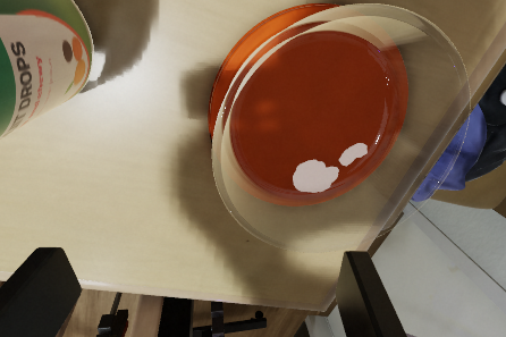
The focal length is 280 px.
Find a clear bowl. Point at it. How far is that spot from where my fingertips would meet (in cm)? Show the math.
Where the fingertips would meet: at (209, 244), depth: about 10.1 cm
Clear bowl: at (312, 132), depth: about 21.4 cm
Forward = object depth - fingertip depth = 21.4 - 10.1 = 11.3 cm
Right of the fingertips: about 6.1 cm
Down from the fingertips: about -6.1 cm
Total distance = sqrt(forward^2 + right^2 + down^2) = sqrt(11.3^2 + 6.1^2 + (-6.1)^2) = 14.2 cm
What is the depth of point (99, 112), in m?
0.20
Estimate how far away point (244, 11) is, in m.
0.18
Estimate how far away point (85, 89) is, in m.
0.19
